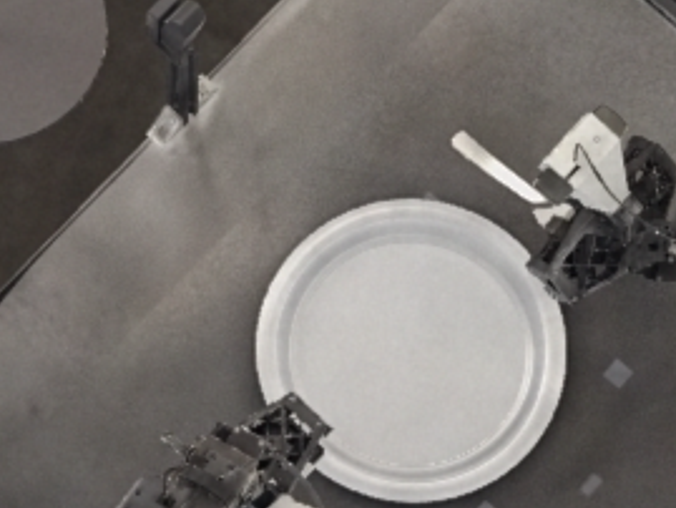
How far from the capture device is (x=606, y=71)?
3.22m

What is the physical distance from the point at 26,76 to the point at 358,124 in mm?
840

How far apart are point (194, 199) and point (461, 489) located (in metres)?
0.34

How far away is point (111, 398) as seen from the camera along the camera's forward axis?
3125 millimetres

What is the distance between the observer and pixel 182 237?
10.384 ft

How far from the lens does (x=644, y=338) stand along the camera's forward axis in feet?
10.36

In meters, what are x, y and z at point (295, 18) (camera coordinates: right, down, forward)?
(-0.037, -0.205, 3.221)

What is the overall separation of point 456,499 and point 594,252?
24.7 cm

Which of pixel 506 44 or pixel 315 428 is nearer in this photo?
pixel 315 428

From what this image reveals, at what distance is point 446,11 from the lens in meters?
3.23

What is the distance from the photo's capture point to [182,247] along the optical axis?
316.3 cm

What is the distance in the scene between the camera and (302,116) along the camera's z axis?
3.20 metres

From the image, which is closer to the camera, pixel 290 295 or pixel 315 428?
pixel 315 428

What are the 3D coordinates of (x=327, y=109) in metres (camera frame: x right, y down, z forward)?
(-0.009, -0.125, 3.201)

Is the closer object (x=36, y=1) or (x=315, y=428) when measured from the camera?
(x=315, y=428)

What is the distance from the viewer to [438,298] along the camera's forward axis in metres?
3.16

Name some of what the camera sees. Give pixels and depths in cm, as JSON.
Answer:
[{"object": "light grey plate", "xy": [415, 343], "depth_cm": 314.7}]

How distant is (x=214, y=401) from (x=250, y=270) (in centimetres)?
11.9
